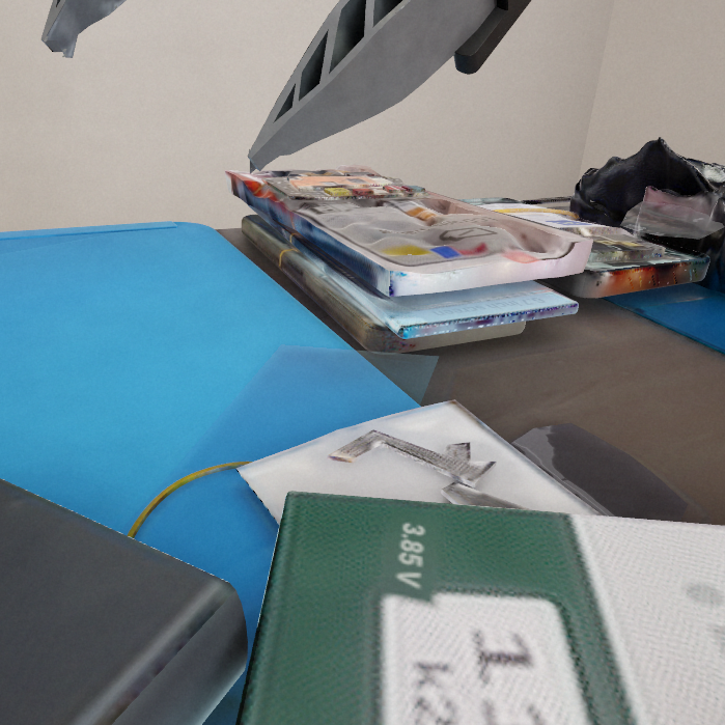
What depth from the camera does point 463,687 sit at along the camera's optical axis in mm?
81

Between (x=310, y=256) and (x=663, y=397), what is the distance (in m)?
0.148

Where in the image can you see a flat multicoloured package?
(457,244)

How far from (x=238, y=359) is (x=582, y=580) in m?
0.137

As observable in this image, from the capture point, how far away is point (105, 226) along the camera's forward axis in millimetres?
338

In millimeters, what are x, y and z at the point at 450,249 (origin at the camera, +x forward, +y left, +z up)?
(236, -33, 42)

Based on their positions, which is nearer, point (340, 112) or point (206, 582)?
point (206, 582)

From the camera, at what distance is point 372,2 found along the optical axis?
0.149 m

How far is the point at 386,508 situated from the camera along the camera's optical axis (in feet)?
0.351

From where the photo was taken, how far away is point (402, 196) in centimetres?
30.4

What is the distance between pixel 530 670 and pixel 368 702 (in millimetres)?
22

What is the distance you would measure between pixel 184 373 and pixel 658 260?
0.722ft

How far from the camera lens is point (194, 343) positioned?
0.707 ft

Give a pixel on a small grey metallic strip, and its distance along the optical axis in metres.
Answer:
(458, 454), 0.149 metres

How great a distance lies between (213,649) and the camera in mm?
84

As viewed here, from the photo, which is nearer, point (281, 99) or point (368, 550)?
point (368, 550)

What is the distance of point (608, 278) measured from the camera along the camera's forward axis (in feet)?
0.872

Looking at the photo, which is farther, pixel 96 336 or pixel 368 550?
pixel 96 336

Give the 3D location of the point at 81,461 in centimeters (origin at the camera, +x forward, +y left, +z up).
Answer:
(15.3, 6.7, -2.4)
